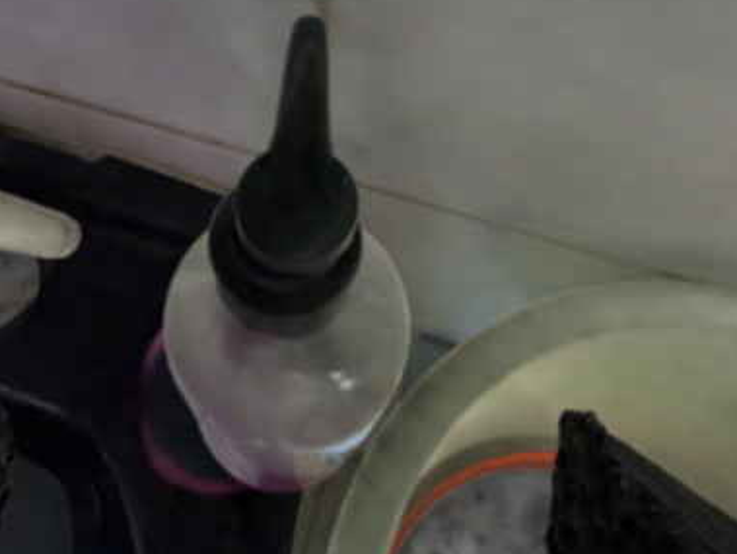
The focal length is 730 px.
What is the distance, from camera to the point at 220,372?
6.59 inches

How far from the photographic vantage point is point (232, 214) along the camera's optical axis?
0.130 meters

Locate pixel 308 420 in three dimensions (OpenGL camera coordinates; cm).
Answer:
(-1.5, -3.3, -17.3)

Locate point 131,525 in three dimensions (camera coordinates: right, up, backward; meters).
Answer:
(-0.093, -0.095, -0.286)

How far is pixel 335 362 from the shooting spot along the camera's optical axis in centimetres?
16.5

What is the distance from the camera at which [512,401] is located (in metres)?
0.320

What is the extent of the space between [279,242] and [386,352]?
7.0 centimetres

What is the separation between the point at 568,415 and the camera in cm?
9.7

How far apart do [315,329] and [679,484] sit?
80mm

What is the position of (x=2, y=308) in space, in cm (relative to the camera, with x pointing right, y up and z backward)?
(-15.0, -1.2, -28.8)

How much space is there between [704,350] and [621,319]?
4.4 centimetres

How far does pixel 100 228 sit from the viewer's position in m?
0.311

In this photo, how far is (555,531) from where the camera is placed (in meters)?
0.101

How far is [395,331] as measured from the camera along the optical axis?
0.592ft

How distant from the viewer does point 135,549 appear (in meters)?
0.284

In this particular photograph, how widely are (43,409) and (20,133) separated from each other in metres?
0.116

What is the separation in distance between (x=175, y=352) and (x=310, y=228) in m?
0.078
